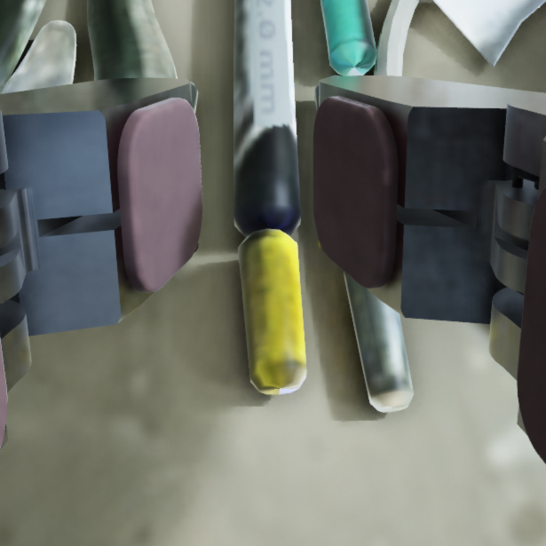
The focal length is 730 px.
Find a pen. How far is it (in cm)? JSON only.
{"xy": [346, 27], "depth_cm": 20.9}
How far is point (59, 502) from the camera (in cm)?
15.5
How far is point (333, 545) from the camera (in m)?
0.153
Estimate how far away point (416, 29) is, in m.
0.228
